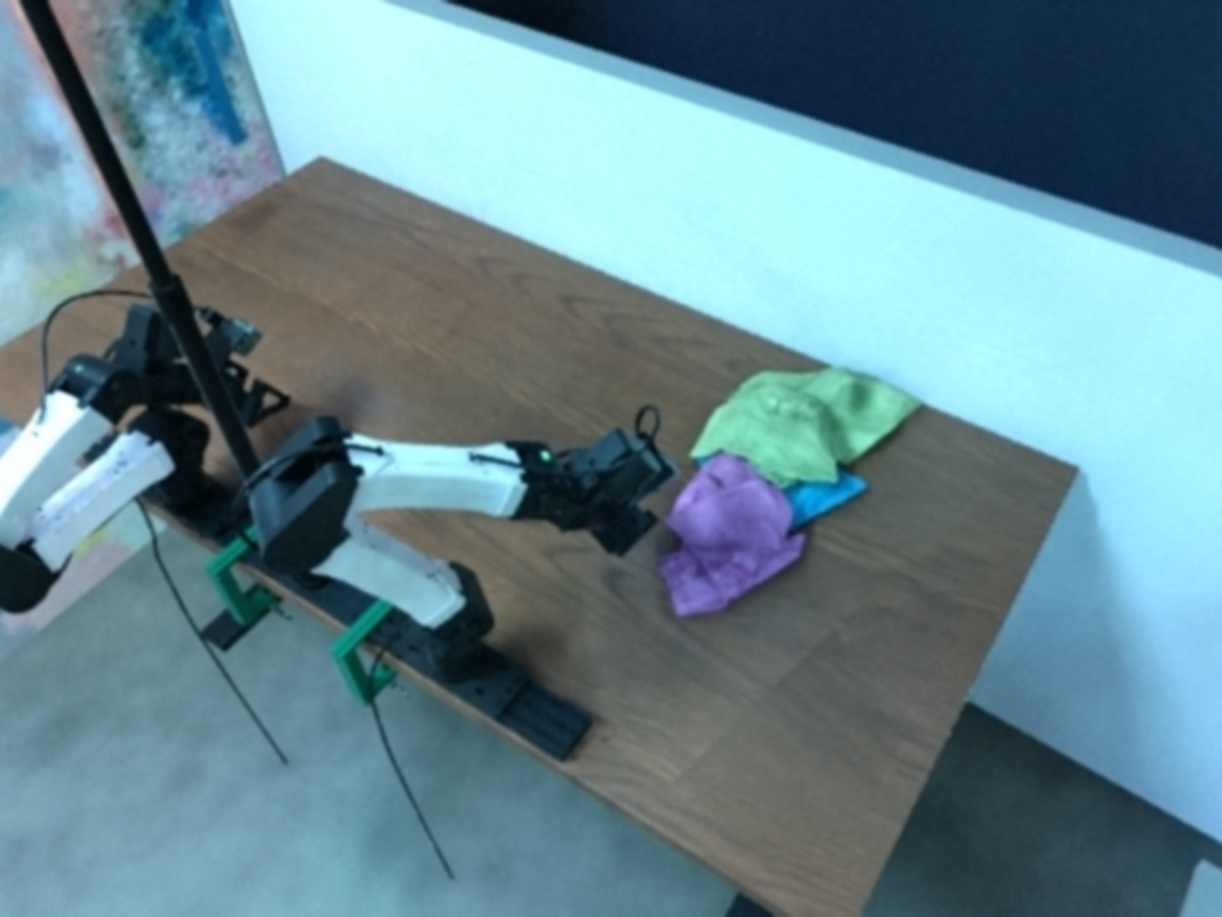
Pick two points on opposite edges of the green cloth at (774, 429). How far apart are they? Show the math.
True size ≈ 30.7 cm
Edges: (702, 434), (899, 421)
Size in the image = √((899 - 702)² + (434 - 421)²) = 197 px
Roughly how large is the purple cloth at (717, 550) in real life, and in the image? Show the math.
True size ≈ 19.8 cm
Edges: (664, 577), (793, 513)
Size in the image = √((793 - 664)² + (577 - 513)²) = 144 px
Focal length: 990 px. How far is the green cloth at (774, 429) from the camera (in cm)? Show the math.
Distance = focal length · true size / size in the image = 990 · 30.7 / 197 = 154.3 cm
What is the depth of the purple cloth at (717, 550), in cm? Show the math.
Distance = focal length · true size / size in the image = 990 · 19.8 / 144 = 136.1 cm
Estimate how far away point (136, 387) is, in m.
1.21
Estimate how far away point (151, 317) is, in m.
1.22
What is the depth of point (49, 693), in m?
2.04
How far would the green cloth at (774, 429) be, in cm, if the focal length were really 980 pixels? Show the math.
Distance = focal length · true size / size in the image = 980 · 30.7 / 197 = 152.7 cm
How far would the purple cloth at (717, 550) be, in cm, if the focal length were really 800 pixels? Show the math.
Distance = focal length · true size / size in the image = 800 · 19.8 / 144 = 110.0 cm
